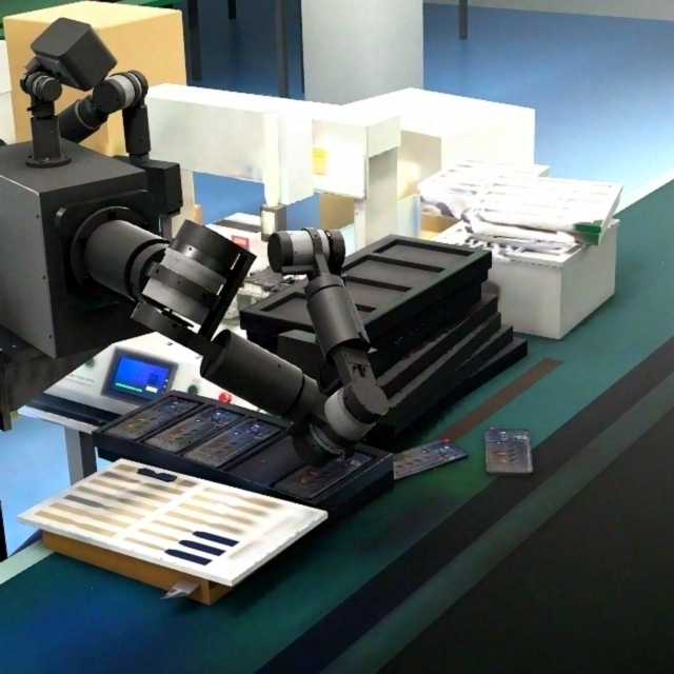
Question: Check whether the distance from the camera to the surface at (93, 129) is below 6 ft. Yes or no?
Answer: no

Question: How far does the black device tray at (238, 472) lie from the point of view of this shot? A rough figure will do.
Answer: 8 ft

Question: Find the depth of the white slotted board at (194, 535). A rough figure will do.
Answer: 7 ft

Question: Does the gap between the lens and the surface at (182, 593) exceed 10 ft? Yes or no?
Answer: no

